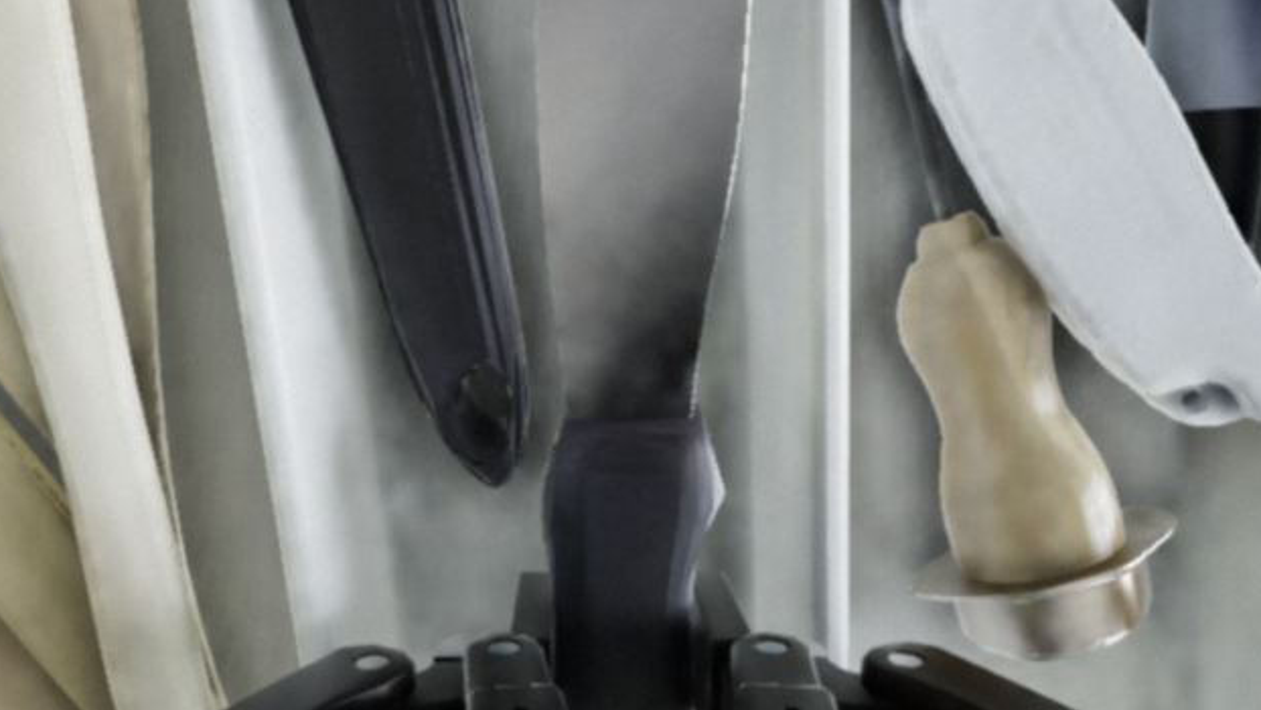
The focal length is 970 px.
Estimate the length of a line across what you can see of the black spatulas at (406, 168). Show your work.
Actual span ≈ 2.5 cm
Opposite edges: (347, 185), (488, 147)
Span in pixels = sqrt((488 - 347)^2 + (185 - 147)^2) = 146 px
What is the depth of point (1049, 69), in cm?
16.0
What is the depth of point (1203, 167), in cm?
16.0
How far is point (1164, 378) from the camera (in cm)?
16.8
